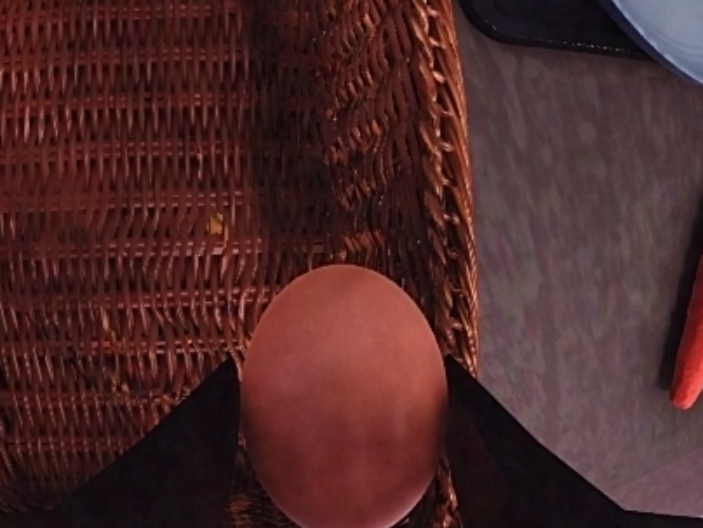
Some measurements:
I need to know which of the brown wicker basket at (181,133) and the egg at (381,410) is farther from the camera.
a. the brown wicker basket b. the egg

a.

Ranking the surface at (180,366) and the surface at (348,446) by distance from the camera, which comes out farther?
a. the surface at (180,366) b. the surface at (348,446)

a.

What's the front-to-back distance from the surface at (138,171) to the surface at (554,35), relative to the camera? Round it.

2 in

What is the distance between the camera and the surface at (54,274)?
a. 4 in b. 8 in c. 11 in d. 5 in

b.

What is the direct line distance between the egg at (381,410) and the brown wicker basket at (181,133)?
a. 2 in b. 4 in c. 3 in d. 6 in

d.

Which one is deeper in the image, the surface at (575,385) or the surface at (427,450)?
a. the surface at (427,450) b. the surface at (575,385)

b.

